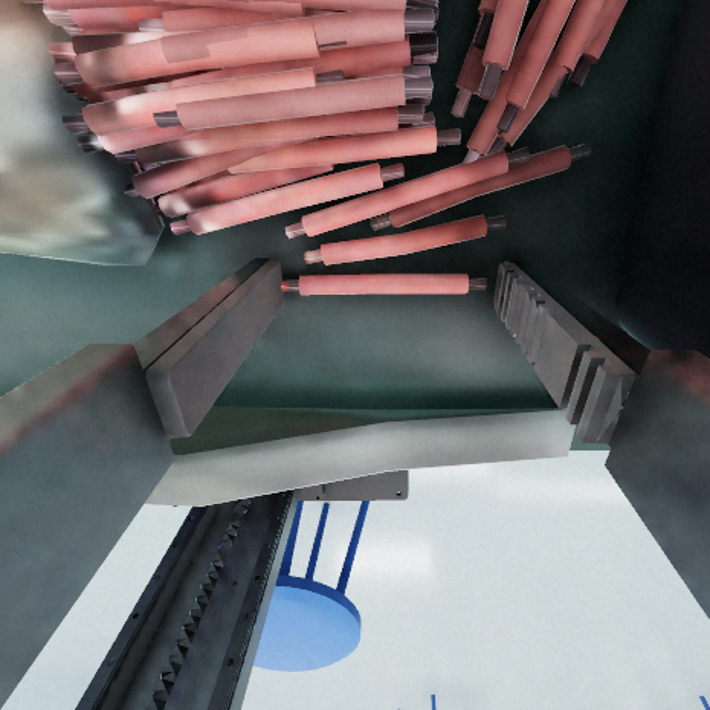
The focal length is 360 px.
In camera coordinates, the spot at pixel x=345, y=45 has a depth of 58 millimetres.
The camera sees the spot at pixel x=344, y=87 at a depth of 60 millimetres.
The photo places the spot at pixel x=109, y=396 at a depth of 44 millimetres.
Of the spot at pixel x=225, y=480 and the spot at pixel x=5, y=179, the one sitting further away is the spot at pixel x=225, y=480.
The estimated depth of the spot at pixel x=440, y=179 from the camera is 77 millimetres.
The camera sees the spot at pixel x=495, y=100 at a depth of 69 millimetres.
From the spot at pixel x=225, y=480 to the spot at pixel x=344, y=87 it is 91 millimetres.
